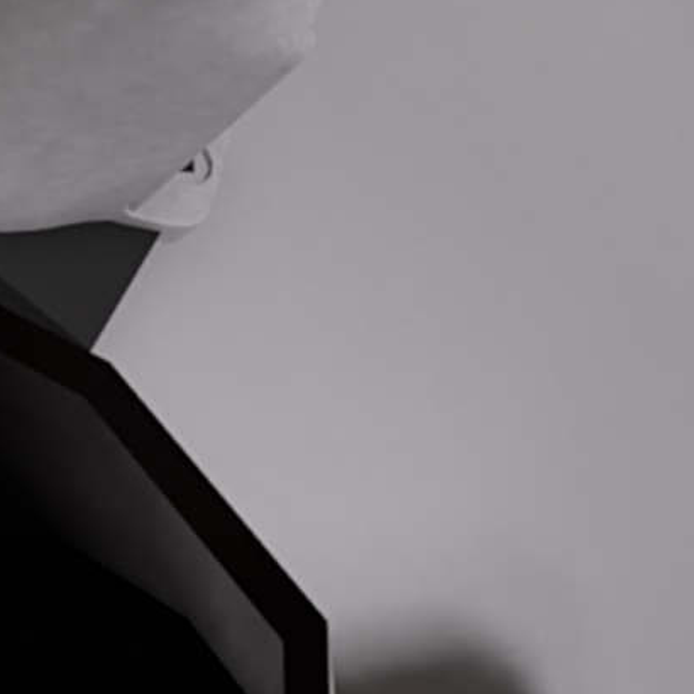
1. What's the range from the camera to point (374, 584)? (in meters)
0.416 meters
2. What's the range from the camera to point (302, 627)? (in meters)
0.164 meters
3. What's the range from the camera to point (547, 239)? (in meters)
0.543 meters
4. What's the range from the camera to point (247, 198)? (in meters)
0.439 meters
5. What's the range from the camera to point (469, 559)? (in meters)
0.448 meters
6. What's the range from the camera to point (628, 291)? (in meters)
0.569 meters
